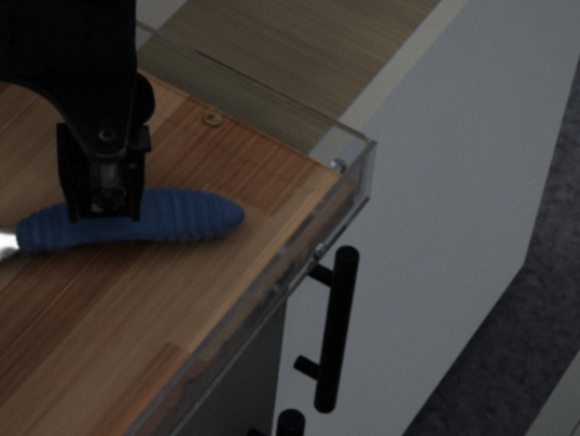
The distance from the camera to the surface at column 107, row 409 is 64.4 cm.
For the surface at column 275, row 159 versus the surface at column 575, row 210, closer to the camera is the surface at column 275, row 159.
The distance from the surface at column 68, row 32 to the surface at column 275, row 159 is 15.2 cm.
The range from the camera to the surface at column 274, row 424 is 101.2 cm.
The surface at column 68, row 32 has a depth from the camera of 59.2 cm.
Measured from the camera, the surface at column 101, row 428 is 63.9 cm away.
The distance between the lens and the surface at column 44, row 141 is 72.2 cm.
